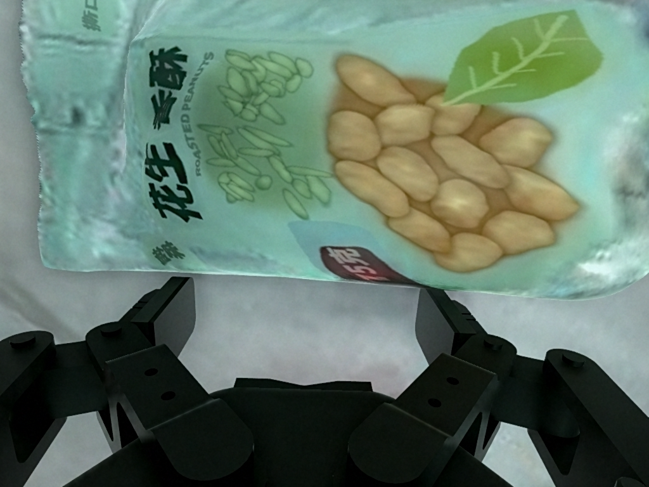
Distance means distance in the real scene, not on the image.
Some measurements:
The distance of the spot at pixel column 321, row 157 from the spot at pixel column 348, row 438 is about 2.8 inches.
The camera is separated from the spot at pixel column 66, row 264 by 5.6 inches.
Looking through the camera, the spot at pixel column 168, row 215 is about 4.9 inches away.
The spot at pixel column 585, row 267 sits 5.0 inches from the camera.
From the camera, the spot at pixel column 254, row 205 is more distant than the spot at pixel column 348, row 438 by 1.7 inches.
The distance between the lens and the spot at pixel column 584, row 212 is 4.7 inches.
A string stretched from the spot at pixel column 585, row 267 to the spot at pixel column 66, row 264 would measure 7.1 inches.
